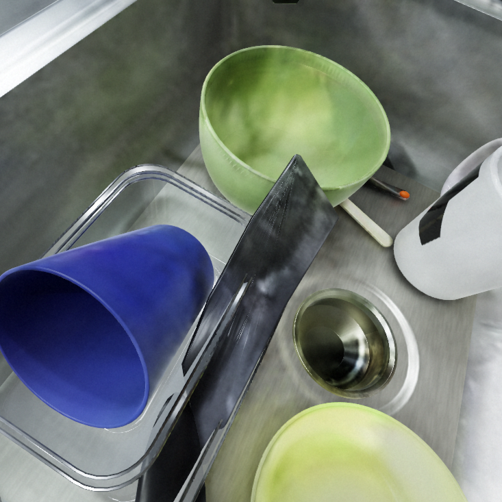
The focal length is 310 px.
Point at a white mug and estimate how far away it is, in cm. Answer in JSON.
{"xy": [473, 227], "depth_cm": 21.1}
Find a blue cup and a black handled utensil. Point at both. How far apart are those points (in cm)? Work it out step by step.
Blue cup: at (85, 302), depth ≈ 18.1 cm
Black handled utensil: at (289, 235), depth ≈ 18.5 cm
Offset in the image plane ≈ 12.5 cm
Depth offset = 18.5 − 18.1 = 0.4 cm
Straight-line distance = √(offset in the image plane² + depth offset²) = √(12.5² + 0.4²) = 12.5 cm
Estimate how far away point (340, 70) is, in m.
0.257
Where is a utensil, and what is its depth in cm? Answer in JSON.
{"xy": [395, 190], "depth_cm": 31.9}
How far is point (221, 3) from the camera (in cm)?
28.3
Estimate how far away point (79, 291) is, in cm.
17.6
